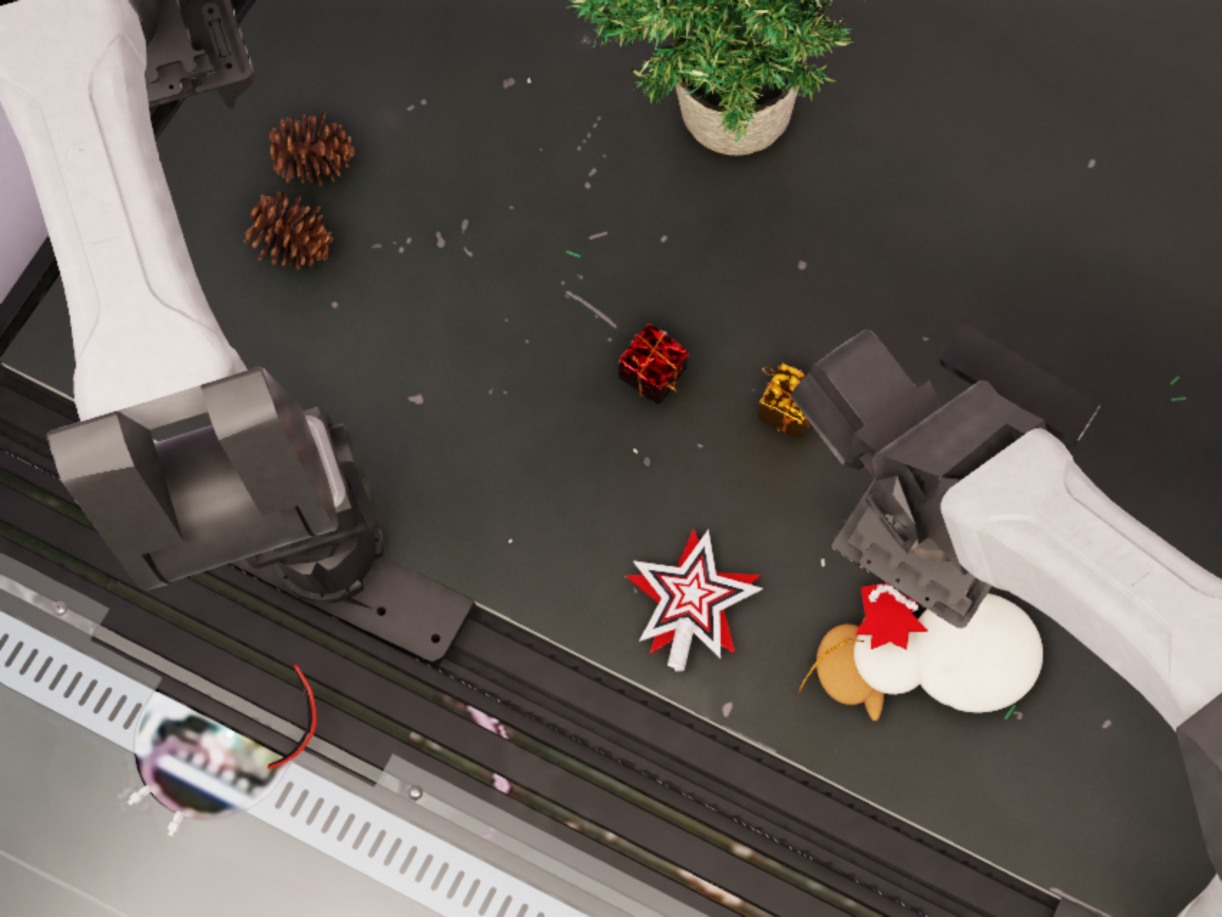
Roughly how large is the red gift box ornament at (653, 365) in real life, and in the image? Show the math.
Real size ≈ 4.2 cm
Endpoints: (637, 391), (671, 338)
Size in pixels = √((671 - 637)² + (391 - 338)²) = 63 px
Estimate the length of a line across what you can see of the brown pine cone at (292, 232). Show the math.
Real size ≈ 5.2 cm
Endpoints: (252, 220), (328, 243)
Size in pixels = √((328 - 252)² + (243 - 220)²) = 79 px
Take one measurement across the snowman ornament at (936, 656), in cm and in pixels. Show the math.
Real size ≈ 14.0 cm
Endpoints: (819, 645), (1041, 667)
Size in pixels = √((1041 - 819)² + (667 - 645)²) = 223 px
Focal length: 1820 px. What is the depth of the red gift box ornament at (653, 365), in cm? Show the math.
Depth = focal length · real size / size in pixels = 1820 · 4.2 / 63 = 121.3 cm
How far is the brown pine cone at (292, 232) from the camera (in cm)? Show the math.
Depth = focal length · real size / size in pixels = 1820 · 5.2 / 79 = 119.8 cm
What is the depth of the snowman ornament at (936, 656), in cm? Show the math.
Depth = focal length · real size / size in pixels = 1820 · 14.0 / 223 = 114.3 cm
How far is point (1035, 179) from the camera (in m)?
1.273
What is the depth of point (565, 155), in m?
1.276
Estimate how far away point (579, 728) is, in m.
1.157
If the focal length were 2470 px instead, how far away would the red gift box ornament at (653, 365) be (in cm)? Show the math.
Depth = focal length · real size / size in pixels = 2470 · 4.2 / 63 = 164.7 cm
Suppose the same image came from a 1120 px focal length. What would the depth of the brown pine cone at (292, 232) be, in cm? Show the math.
Depth = focal length · real size / size in pixels = 1120 · 5.2 / 79 = 73.7 cm
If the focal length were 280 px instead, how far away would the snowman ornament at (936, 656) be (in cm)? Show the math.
Depth = focal length · real size / size in pixels = 280 · 14.0 / 223 = 17.6 cm
